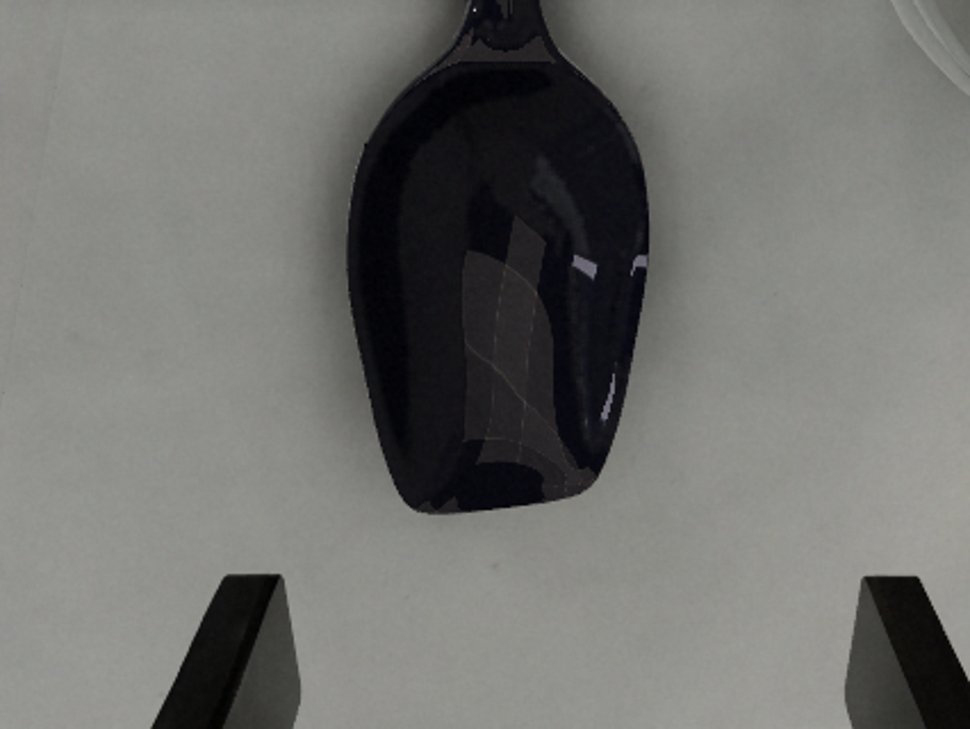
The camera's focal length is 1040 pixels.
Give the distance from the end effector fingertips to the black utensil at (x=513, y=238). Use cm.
About 7.8 cm.
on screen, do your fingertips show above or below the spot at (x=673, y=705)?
Above.
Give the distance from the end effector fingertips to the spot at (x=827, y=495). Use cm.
About 15.8 cm.
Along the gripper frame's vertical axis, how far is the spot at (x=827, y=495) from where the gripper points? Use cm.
6.9 cm down.
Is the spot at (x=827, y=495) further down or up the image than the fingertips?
Up.
